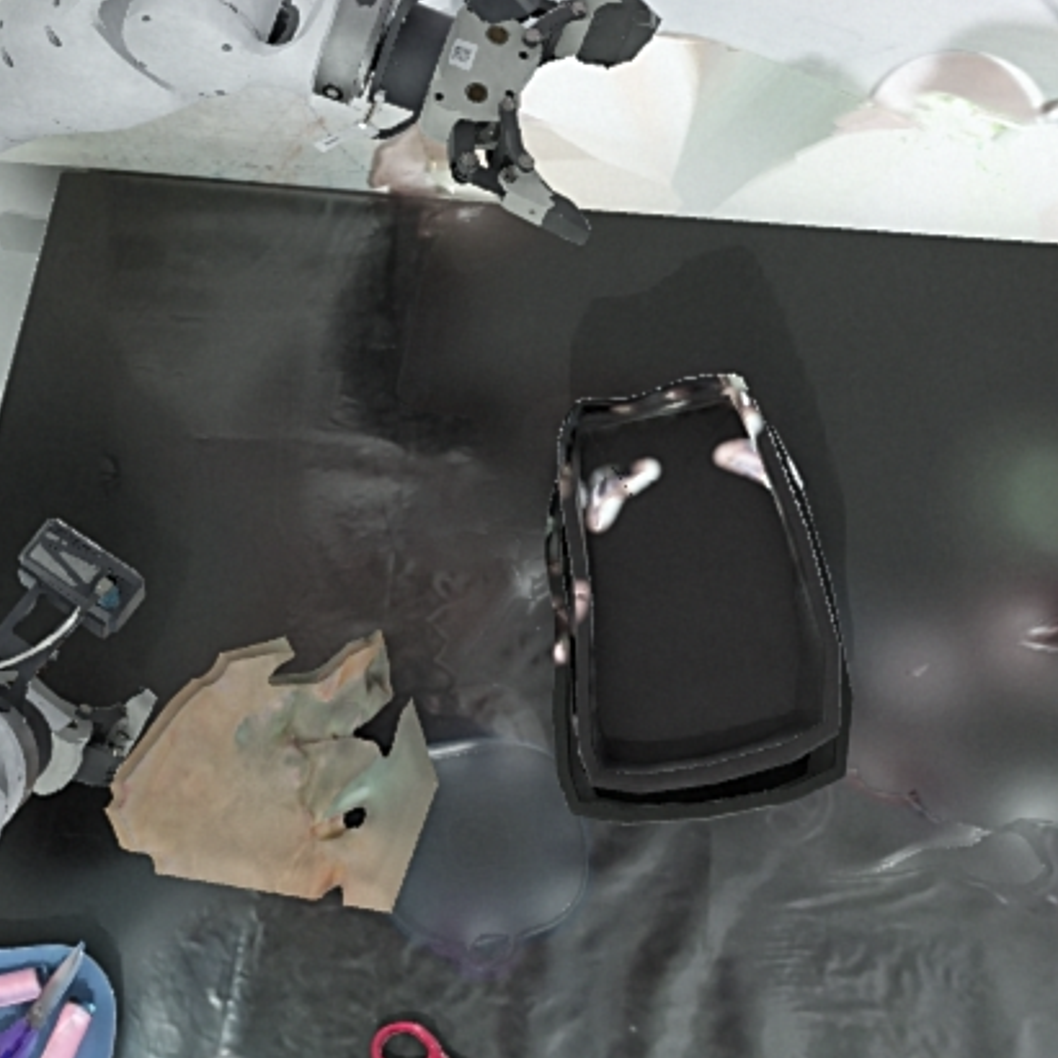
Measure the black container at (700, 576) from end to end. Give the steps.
Physical size: about 27.5 cm
Endpoints: (681, 379), (710, 817)
Size in pixels = sqrt((710 - 681)^2 + (817 - 379)^2) = 439 px
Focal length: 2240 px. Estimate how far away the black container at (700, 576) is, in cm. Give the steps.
Distance from the camera = focal length * physical size / size in pixels = 2240 * 27.5 / 439 = 140.3 cm
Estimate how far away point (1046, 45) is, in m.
1.365
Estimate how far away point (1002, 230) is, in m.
1.545
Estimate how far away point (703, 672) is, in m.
1.382
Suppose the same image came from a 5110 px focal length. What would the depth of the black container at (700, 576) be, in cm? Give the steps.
Distance from the camera = focal length * physical size / size in pixels = 5110 * 27.5 / 439 = 320.1 cm
